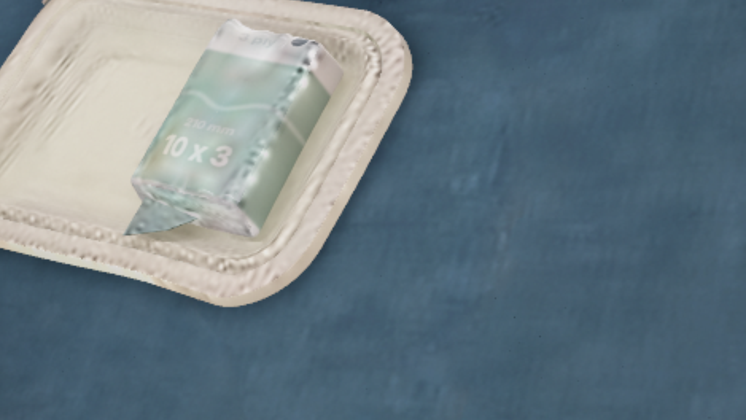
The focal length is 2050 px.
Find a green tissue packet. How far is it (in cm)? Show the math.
Position in the image: (244, 134)
Opposite edges: (185, 224), (286, 33)
Apparent size = sqrt((286 - 185)^2 + (224 - 33)^2) = 216 px
Physical size ≈ 8.0 cm
Depth = focal length * physical size / apparent size = 2050 * 8.0 / 216 = 75.9 cm
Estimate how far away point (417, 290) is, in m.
0.679
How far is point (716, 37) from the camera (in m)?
0.691
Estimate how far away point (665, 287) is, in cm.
64.0
